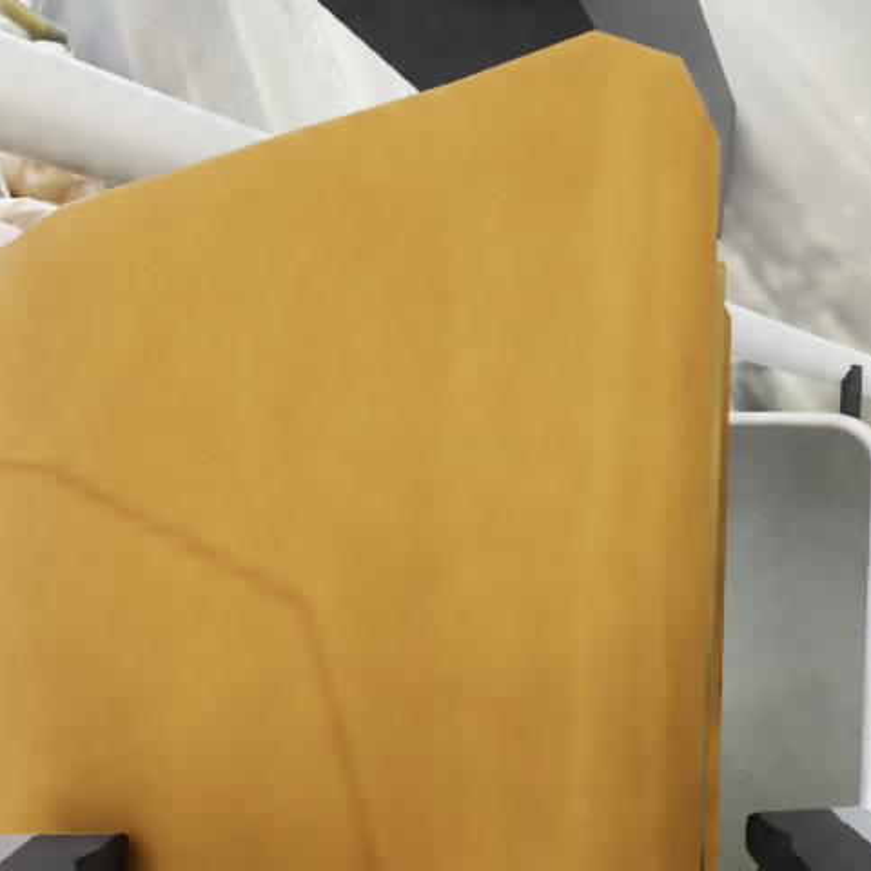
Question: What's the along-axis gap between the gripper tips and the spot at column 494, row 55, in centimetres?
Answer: 25.3 cm forward.

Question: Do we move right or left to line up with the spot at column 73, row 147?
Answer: Left, judging by the image.

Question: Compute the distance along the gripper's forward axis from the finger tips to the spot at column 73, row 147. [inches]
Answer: 2.1 in more.

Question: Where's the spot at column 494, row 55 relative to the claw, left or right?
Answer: Going by the photo, right.

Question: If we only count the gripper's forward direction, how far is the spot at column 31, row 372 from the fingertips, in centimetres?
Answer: Estimated 0.9 cm.

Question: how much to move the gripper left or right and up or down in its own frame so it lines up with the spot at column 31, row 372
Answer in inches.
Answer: Go 2.5 in left and 2.7 in up.

